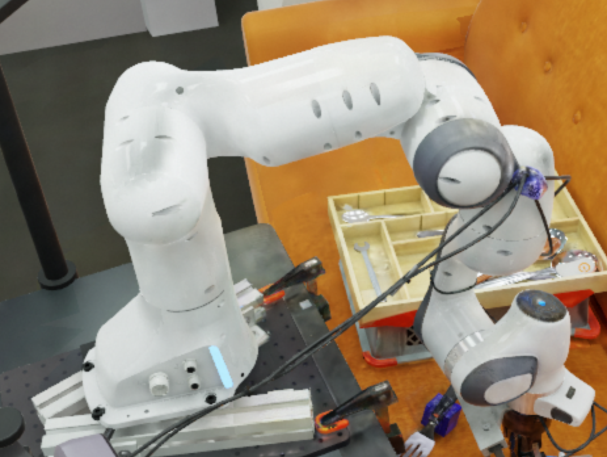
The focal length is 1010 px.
Euclidean distance the black handled slotted spatula at (438, 418) to the spot at pixel (466, 447) (m) ... 0.06
the black handled slotted spatula at (438, 418) depth from viewpoint (m) ... 1.63
viewer distance to the spot at pixel (500, 171) (m) ... 1.05
